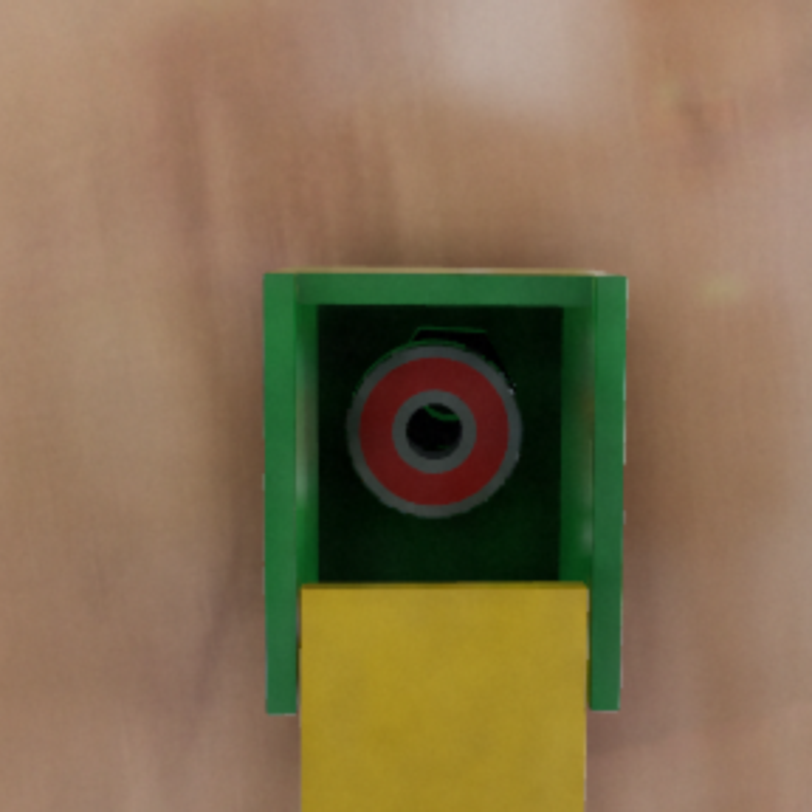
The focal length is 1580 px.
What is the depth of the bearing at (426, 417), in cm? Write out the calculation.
Real size ~ 1.9 cm
Edges: (393, 350), (473, 510)
Apparent size = sqrt((473 - 393)**2 + (510 - 350)**2) = 179 px
Distance = focal length * real size / apparent size = 1580 * 1.9 / 179 = 16.8 cm
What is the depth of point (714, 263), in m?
0.185
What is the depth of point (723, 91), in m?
0.183
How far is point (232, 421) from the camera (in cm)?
18.3
